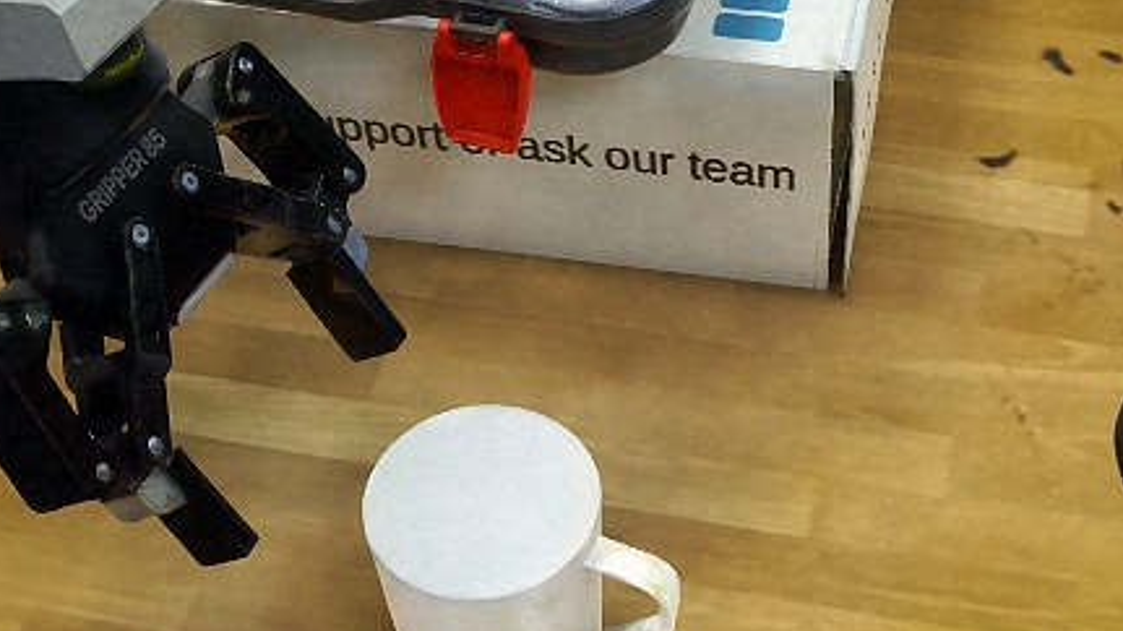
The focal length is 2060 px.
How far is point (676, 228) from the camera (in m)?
0.77
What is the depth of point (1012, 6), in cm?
88.9
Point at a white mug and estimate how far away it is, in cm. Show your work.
Pixel: (452, 494)
Endpoints: (393, 621), (601, 503)
Span in the image = √((601 − 393)² + (621 − 503)²) = 239 px
Actual span ≈ 7.5 cm
Distance from the camera = focal length × actual span / span in the image = 2060 × 7.5 / 239 = 64.6 cm
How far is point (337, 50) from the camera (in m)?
0.73
